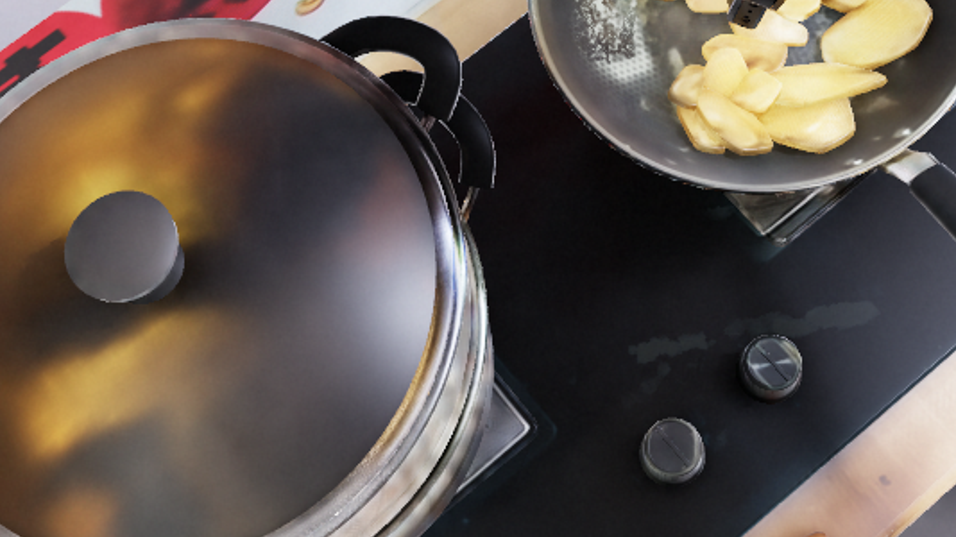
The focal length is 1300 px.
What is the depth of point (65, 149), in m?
0.701
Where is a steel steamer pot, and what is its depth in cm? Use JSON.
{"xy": [398, 519], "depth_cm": 72.5}
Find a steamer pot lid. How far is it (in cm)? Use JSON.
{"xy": [247, 292], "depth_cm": 65.1}
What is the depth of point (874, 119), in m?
0.907
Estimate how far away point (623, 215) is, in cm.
100.8
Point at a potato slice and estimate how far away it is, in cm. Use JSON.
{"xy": [795, 127], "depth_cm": 91.8}
